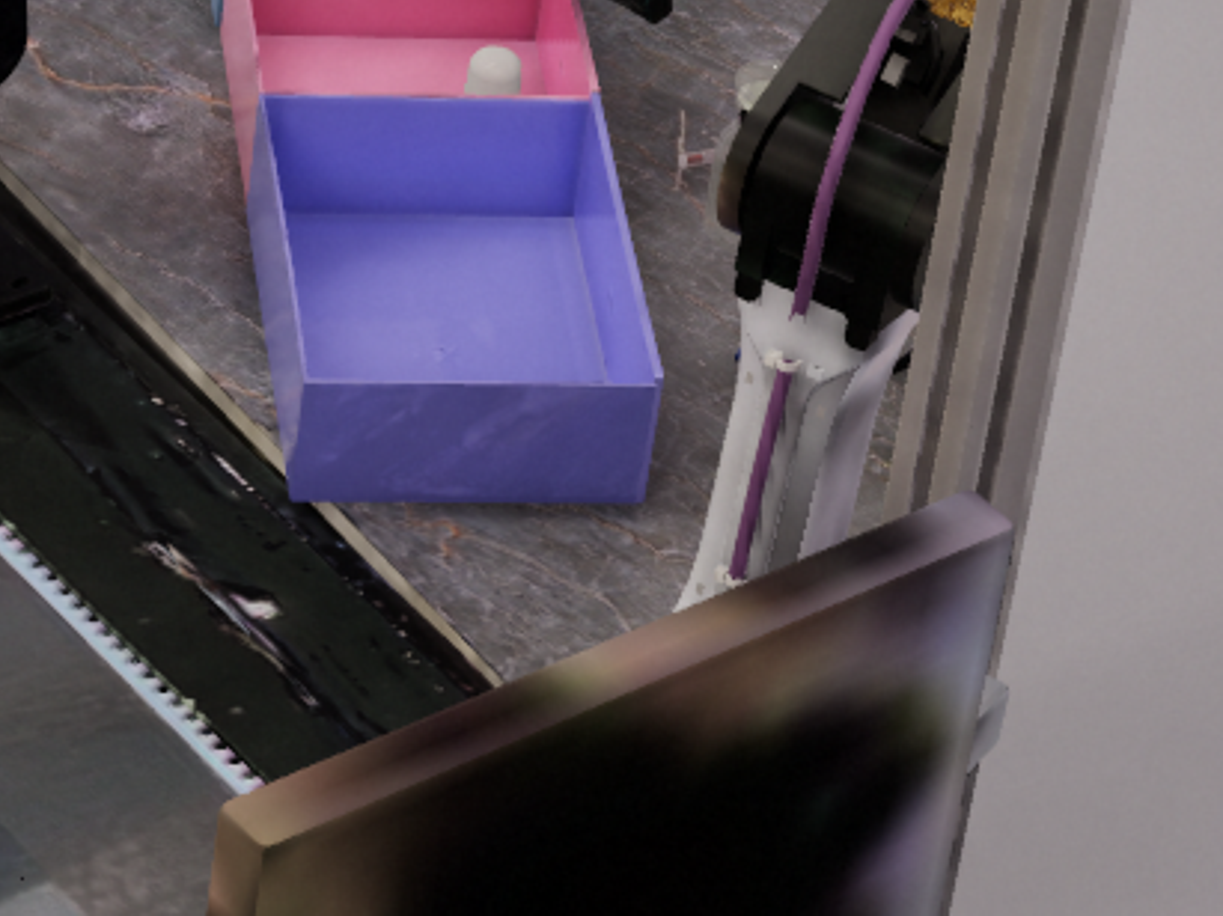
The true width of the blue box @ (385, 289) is 19 centimeters.
